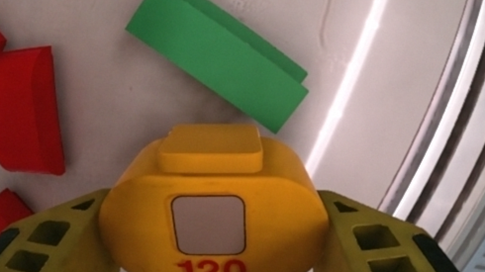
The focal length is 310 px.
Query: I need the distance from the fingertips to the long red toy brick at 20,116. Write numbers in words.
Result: four inches
